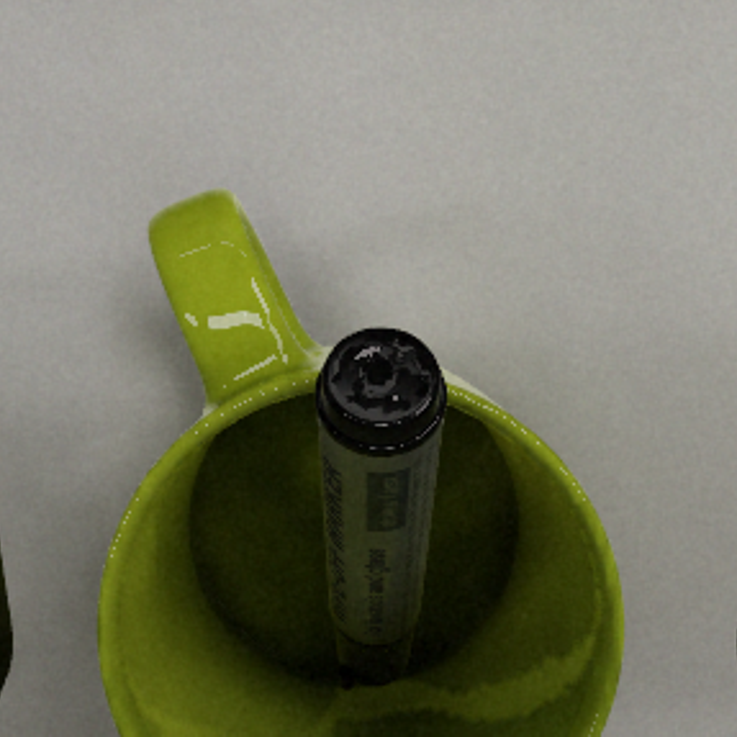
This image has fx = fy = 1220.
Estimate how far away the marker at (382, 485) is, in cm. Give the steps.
Physical size ≈ 1.8 cm
Edges: (320, 485), (436, 485)
Apparent size = 436 - 320 = 116 px
Depth = focal length × physical size / apparent size = 1220 × 1.8 / 116 = 18.9 cm
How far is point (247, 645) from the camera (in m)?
0.282
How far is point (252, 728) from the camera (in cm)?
24.2
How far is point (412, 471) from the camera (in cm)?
17.8
